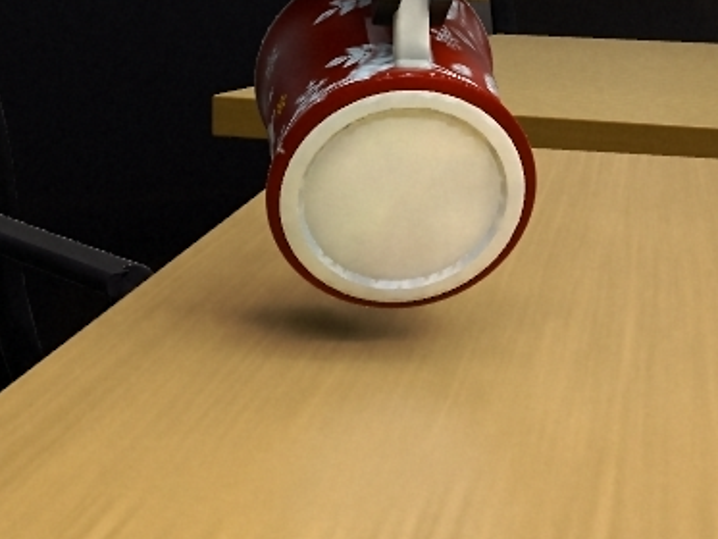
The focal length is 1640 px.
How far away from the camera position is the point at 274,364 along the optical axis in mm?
566

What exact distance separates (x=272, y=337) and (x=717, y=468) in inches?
7.17

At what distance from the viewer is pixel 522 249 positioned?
0.760m

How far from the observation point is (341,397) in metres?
0.533

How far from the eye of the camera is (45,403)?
51.4 centimetres

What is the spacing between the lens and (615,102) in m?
1.270

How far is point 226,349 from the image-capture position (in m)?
0.582

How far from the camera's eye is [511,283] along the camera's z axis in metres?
0.694

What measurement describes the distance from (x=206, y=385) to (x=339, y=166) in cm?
8.7

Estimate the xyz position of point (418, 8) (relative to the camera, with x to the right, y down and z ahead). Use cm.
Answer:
(2.0, -8.7, 55.5)

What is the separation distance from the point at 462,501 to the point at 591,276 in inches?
11.08

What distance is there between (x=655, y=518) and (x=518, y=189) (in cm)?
15.7

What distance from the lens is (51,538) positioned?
0.409m

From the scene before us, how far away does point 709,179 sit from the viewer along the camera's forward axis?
3.135 ft

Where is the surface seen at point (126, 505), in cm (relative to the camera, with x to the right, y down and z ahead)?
(-6.2, 6.3, 43.3)

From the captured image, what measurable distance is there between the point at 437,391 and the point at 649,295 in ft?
0.560

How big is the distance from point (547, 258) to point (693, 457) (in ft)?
0.850

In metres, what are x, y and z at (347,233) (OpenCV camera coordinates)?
(-0.004, -0.012, 0.571)
